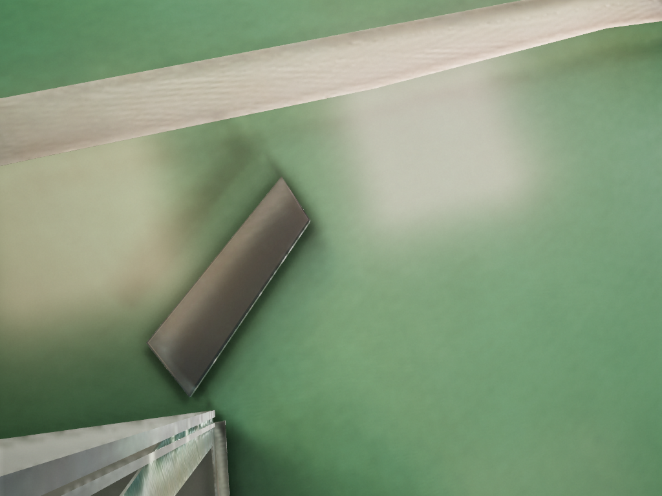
1. From the dark flat strip @ x=201, y=343, how far is the point at x=631, y=283? (in meters) Answer in JSON.
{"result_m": 0.26}
2. For this image, is the camera closer to the dark flat strip @ x=201, y=343 or not, when compared with the point at x=631, y=283? Answer in JSON.
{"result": true}
3. how far is the point at x=444, y=219 from the point at x=553, y=367 in real life
(in meters) Answer in JSON.
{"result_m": 0.11}
4. How much distance separates the camera from the point at x=220, y=233? (in meters) Answer in JSON.
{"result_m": 0.29}
5. Depth of the point at x=444, y=219 from the viewer? (in meters) Answer in JSON.
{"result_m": 0.31}
6. Give me the direct distance from the point at x=192, y=281 to the point at x=220, y=233. (in meters) Answer in JSON.
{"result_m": 0.03}
7. How far is the point at x=553, y=367 from me, looking through this camera? (in meters) Answer in JSON.
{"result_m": 0.30}
